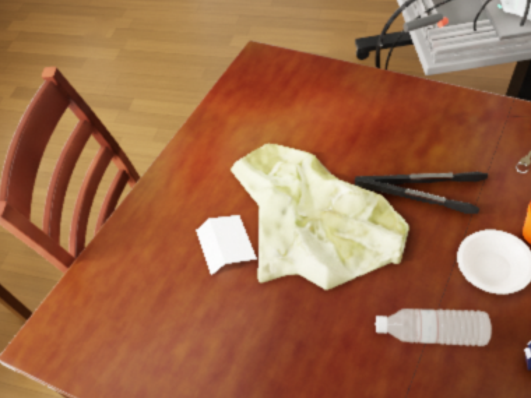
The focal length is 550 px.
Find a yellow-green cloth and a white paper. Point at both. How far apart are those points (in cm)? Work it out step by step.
Yellow-green cloth: at (296, 204), depth ≈ 117.8 cm
White paper: at (214, 240), depth ≈ 115.3 cm
Gap in the image plane ≈ 19.3 cm
Depth gap = 117.8 - 115.3 = 2.5 cm
Straight-line distance = √(gap in the image plane² + depth gap²) = √(19.3² + 2.5²) = 19.5 cm
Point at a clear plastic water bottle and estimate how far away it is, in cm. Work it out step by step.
Position in the image: (432, 326)
Edges: (387, 324), (491, 328)
Size in the image = √((491 - 387)² + (328 - 324)²) = 104 px
True size ≈ 17.5 cm
Depth = focal length · true size / size in the image = 550 · 17.5 / 104 = 92.5 cm
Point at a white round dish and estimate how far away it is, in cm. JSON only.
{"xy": [502, 273], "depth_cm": 105.0}
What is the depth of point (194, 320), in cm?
108.6
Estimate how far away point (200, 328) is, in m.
1.07
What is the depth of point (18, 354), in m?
1.10
